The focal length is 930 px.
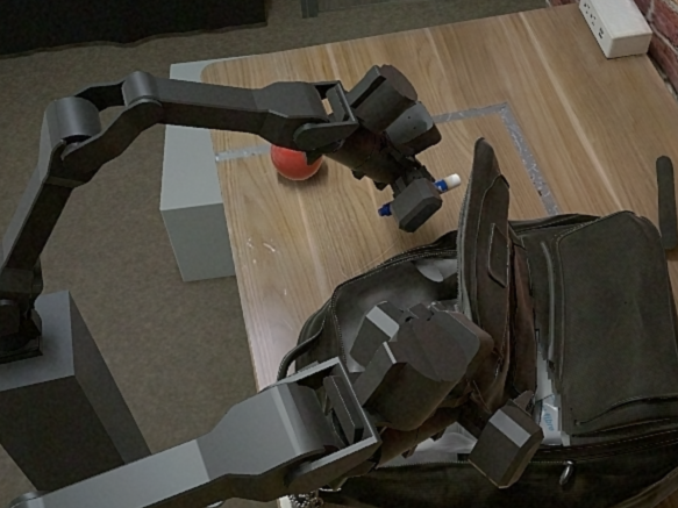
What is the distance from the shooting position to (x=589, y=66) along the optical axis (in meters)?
1.523

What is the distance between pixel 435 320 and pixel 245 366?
5.007ft

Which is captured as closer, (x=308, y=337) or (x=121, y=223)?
(x=308, y=337)

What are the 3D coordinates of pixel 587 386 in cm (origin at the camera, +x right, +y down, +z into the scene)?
(26.7, 14.2, 98.2)

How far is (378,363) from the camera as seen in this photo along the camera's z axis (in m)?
0.645

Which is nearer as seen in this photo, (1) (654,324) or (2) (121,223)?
(1) (654,324)

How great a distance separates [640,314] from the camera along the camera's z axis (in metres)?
0.998

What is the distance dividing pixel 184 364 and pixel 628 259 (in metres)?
1.392

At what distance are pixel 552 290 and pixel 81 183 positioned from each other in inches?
21.52

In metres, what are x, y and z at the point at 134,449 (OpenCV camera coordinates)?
(-0.340, 0.325, 1.554)

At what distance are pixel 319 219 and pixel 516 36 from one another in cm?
51.0

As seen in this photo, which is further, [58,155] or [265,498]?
[58,155]

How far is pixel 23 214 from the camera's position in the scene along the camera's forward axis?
1.069 metres

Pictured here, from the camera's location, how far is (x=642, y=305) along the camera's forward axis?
3.306 ft

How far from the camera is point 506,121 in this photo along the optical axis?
4.782 feet

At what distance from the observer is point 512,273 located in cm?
102.2

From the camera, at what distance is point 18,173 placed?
8.651 ft

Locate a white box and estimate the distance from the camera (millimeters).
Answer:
(614, 13), 1530 millimeters
